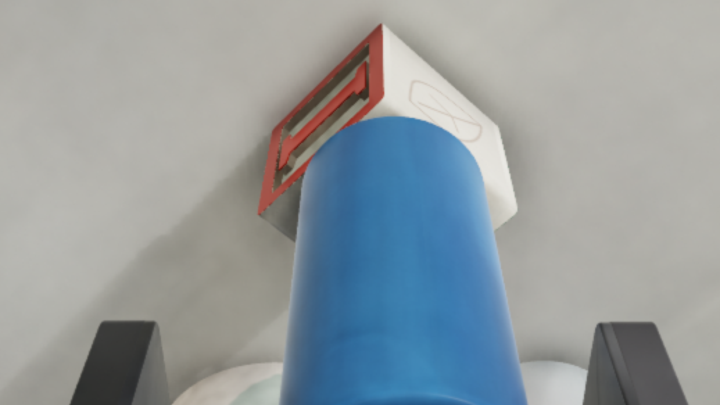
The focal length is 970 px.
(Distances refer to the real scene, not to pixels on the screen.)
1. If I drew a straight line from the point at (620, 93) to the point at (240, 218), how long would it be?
3.0 inches
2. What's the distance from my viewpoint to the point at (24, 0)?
6.7 inches
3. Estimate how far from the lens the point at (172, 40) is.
6.8 inches
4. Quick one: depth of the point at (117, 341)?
4.4 inches
